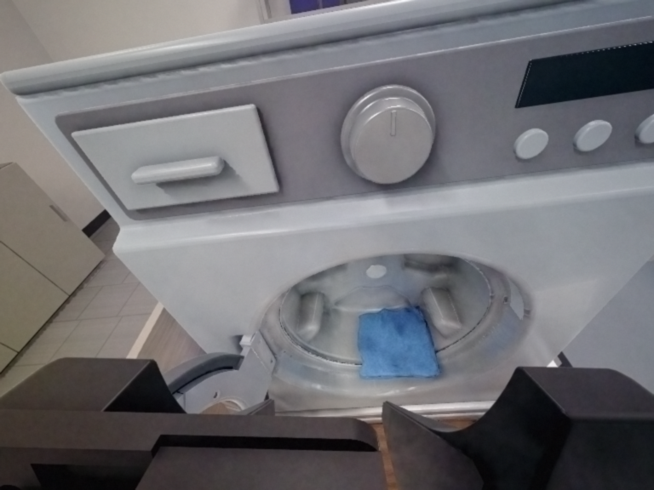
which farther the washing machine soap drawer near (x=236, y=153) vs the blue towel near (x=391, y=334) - The blue towel.
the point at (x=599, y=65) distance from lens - 0.12m.
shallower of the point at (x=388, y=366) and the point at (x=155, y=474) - The point at (x=155, y=474).
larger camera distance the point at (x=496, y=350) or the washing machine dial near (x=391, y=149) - The point at (x=496, y=350).
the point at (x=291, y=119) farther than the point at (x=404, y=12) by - 0.03m.
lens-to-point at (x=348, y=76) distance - 0.13m.
